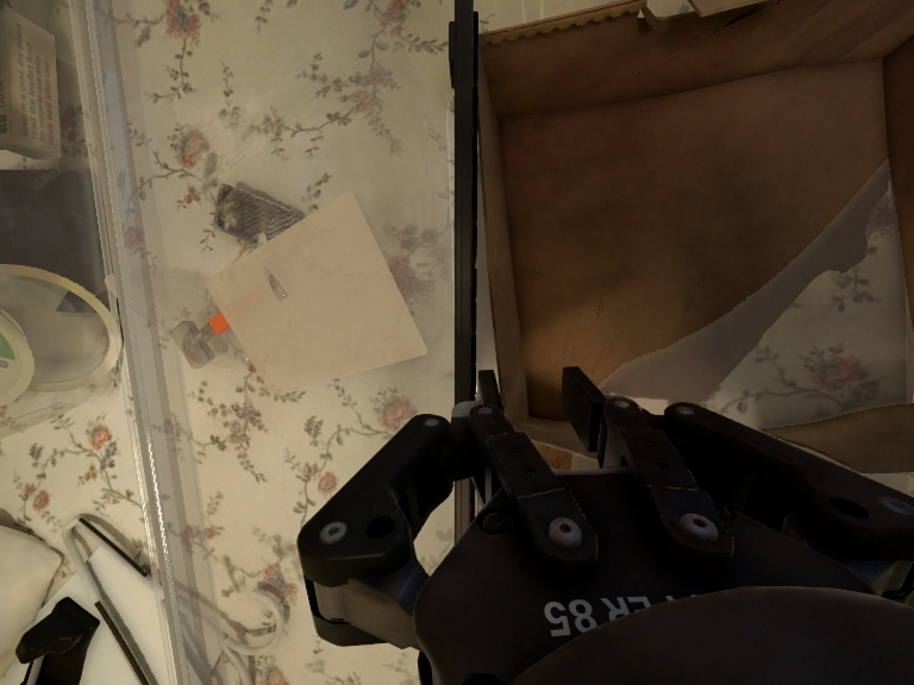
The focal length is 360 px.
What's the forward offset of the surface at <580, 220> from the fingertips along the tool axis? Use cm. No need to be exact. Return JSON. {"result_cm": 16}
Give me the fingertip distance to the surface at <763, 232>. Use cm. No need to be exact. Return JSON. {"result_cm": 25}
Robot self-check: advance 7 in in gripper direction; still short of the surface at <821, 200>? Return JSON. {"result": false}
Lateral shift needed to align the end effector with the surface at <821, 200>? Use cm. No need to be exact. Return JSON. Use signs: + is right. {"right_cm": 23}
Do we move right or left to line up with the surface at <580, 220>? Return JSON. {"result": "right"}
